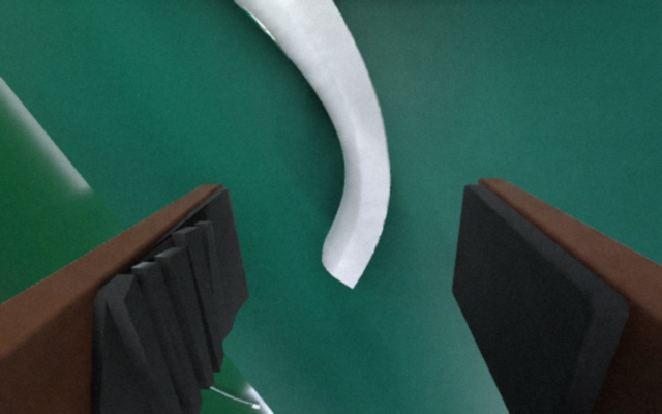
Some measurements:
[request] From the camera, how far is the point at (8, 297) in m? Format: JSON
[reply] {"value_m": 0.207}
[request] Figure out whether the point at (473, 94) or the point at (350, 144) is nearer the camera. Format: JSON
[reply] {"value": "point at (350, 144)"}
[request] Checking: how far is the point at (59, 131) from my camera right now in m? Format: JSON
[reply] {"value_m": 0.143}
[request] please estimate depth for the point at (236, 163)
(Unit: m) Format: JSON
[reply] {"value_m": 0.143}
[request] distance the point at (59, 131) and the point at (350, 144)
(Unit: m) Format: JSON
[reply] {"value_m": 0.138}
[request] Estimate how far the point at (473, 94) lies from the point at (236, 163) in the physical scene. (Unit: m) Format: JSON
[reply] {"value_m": 0.104}
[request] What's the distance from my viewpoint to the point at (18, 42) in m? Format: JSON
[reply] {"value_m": 0.129}
